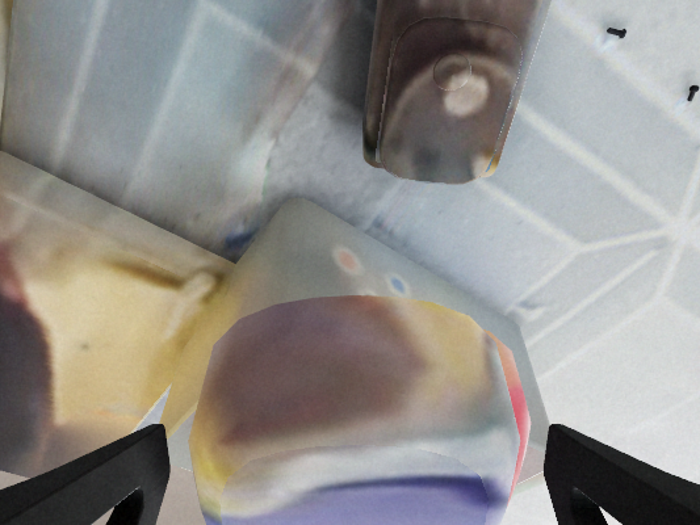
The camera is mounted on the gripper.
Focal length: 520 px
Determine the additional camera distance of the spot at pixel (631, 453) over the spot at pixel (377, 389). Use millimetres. Approximately 262 mm
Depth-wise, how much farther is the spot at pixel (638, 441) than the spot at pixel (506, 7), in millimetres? Approximately 202 mm
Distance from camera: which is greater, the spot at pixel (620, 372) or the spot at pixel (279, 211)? The spot at pixel (620, 372)
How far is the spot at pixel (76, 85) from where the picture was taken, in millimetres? Approximately 184 mm
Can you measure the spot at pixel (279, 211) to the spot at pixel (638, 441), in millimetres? Approximately 292 mm
